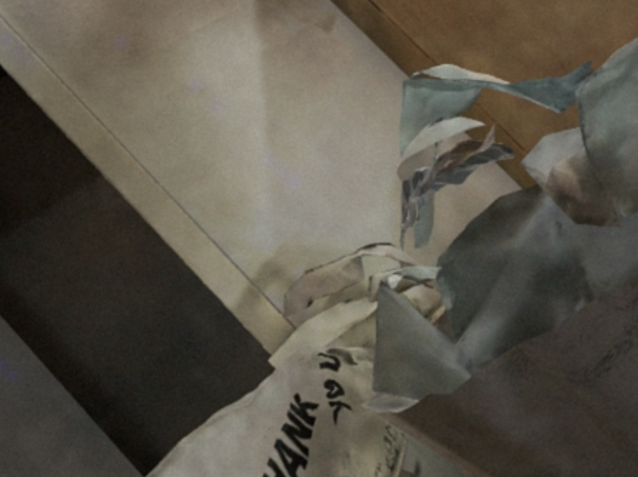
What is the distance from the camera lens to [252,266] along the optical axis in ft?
1.48

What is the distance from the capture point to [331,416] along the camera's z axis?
320mm

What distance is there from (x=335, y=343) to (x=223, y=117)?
31.9cm

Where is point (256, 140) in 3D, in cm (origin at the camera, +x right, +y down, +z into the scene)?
(-8.0, -13.2, 48.9)

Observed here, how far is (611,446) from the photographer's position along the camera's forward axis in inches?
5.51

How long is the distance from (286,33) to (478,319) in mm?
479

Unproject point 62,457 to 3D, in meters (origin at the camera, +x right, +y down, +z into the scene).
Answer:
(-0.695, 0.593, 1.168)

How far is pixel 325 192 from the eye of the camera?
1.605ft

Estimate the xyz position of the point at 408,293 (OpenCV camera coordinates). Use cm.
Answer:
(11.5, 6.8, 46.7)

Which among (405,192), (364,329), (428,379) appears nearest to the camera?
(428,379)

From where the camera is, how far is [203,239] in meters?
0.44

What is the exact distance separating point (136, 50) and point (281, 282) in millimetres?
360

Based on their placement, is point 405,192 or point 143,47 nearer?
point 405,192

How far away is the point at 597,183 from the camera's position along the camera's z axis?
17.2cm

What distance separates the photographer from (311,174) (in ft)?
1.61

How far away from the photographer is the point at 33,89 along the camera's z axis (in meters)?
0.45

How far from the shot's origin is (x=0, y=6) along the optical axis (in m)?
0.47

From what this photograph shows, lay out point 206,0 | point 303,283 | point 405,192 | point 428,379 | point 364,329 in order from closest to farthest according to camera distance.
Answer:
point 428,379
point 405,192
point 303,283
point 364,329
point 206,0

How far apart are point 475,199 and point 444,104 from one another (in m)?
0.20

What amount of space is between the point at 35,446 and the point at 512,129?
1.40 metres

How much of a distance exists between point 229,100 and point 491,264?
0.39 m

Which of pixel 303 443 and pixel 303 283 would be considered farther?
pixel 303 283
